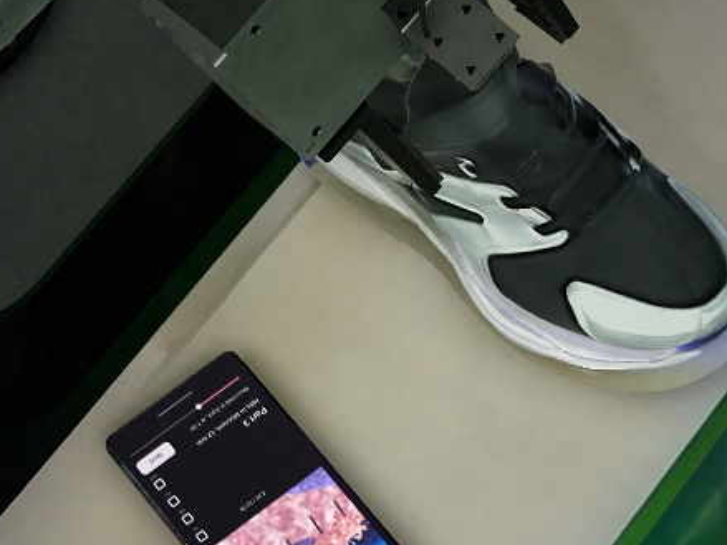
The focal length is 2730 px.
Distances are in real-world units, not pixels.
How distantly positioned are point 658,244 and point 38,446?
0.88m

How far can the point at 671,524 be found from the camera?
126.5 centimetres

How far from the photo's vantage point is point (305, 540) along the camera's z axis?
1.22 meters

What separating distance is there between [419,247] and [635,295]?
129mm

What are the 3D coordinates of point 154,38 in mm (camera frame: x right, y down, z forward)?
(-134, -150, 1753)

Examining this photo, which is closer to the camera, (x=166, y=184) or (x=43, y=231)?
(x=43, y=231)

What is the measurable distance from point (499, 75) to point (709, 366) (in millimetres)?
172

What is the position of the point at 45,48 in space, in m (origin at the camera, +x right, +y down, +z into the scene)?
(-0.204, -0.144, 1.756)

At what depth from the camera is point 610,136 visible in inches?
47.40

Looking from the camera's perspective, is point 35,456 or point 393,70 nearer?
point 393,70

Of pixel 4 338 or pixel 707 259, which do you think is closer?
pixel 707 259

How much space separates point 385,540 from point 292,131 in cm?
28.3

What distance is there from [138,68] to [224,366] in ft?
1.72

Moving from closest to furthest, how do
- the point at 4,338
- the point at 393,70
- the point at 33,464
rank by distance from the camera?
the point at 393,70
the point at 4,338
the point at 33,464

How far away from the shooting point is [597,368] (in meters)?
1.23

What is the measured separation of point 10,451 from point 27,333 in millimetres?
172

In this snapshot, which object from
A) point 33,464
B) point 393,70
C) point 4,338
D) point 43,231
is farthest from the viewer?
point 33,464

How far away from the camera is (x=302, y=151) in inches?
39.49

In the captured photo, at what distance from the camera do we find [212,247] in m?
2.05

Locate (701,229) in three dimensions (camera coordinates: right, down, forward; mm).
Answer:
(150, -19, 1207)

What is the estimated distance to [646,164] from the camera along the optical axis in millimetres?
1213

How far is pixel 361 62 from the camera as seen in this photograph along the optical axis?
3.271 ft

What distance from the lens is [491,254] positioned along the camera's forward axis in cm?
122.3
